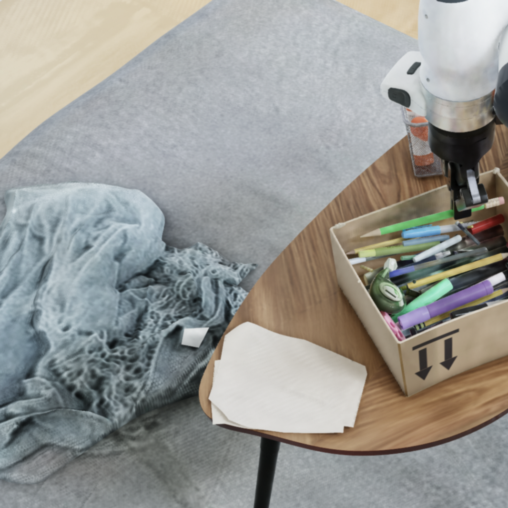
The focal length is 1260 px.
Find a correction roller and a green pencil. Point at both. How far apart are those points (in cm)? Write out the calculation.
Correction roller: pixel (385, 297), depth ≈ 150.6 cm
Green pencil: pixel (388, 230), depth ≈ 153.3 cm
Difference in the image plane ≈ 8.2 cm
Depth difference = 153.3 - 150.6 = 2.7 cm
Straight-line distance = sqrt(difference in the image plane^2 + depth difference^2) = sqrt(8.2^2 + 2.7^2) = 8.6 cm
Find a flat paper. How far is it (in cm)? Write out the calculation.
Location: (281, 401)
Edges: (214, 369), (359, 405)
Span in the image = sqrt((359 - 214)^2 + (405 - 369)^2) = 149 px
Actual span ≈ 18.8 cm
Distance from the camera = focal length * actual span / span in the image = 1260 * 18.8 / 149 = 159.0 cm
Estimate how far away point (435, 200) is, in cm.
157.4
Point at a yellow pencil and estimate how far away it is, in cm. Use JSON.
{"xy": [468, 268], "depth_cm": 153.5}
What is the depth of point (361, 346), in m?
1.55
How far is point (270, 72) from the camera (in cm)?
259.0
